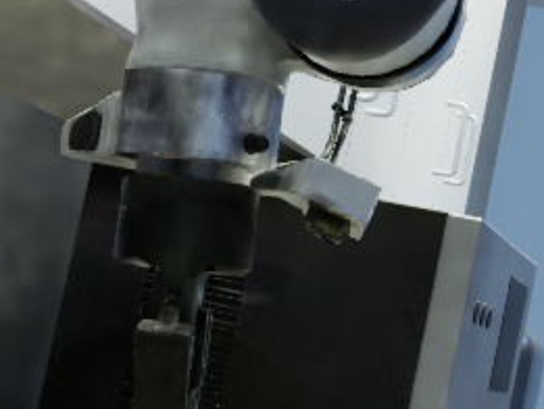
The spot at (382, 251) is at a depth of 1.40 m.
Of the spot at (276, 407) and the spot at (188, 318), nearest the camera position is the spot at (188, 318).
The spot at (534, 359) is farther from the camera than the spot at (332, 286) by 0.51 m.
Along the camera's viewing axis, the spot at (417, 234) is 1.39 m out.
